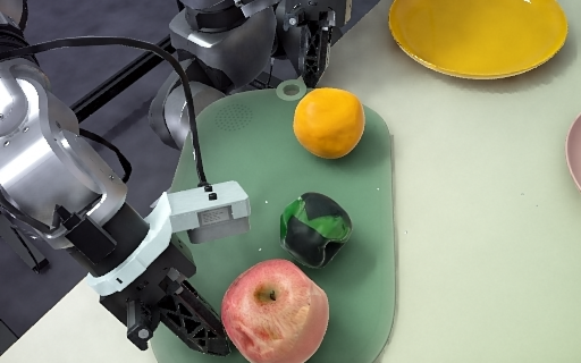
Q: What's the range from the camera to the orange fruit at (314, 136)?
A: 48.4 cm, roughly.
Q: In terms of distance from the camera, does the pink apple at (293, 306) exceed the point at (488, 323)?
A: No
Q: Next, the distance between the orange fruit at (314, 136) and the pink apple at (293, 306).
A: Close to 17.4 cm.
Q: Which of the point at (460, 311) and the point at (251, 11) is the camera farther from?
A: The point at (251, 11), I'd say.
Q: Tell me whether the point at (45, 30) is closer to the camera than the point at (85, 108).
A: No
Q: From the camera, how far is the point at (493, 50)?
A: It's roughly 60.4 cm from the lens.
Q: Depth of the point at (202, 324) from the viewer?
A: Estimated at 38.4 cm.
